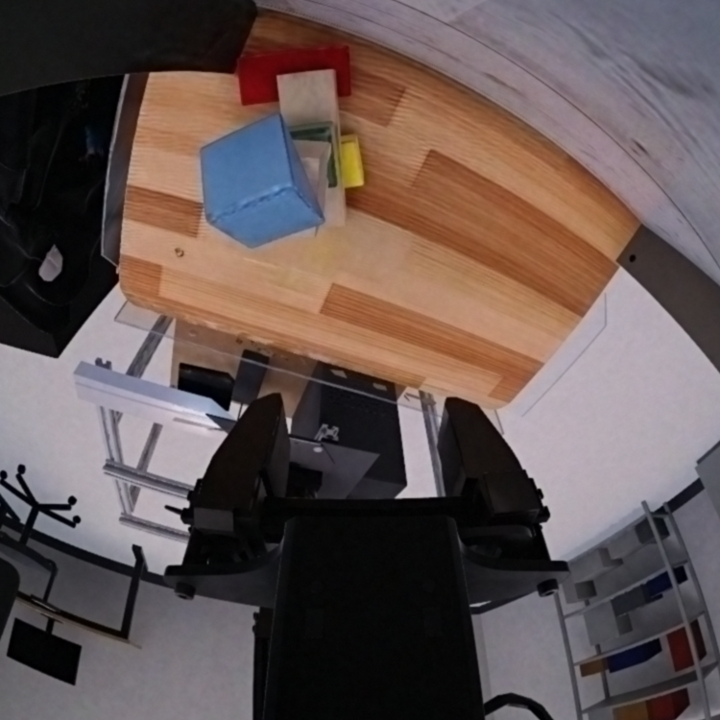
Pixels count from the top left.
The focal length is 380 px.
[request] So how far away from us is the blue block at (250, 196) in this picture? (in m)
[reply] 0.096m.
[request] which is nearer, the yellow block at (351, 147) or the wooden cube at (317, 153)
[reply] The wooden cube.
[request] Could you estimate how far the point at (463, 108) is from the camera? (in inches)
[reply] 7.7in.
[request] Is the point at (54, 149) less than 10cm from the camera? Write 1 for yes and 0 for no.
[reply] 0
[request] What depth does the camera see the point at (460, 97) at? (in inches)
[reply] 7.5in.
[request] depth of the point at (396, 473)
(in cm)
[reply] 61.7cm.
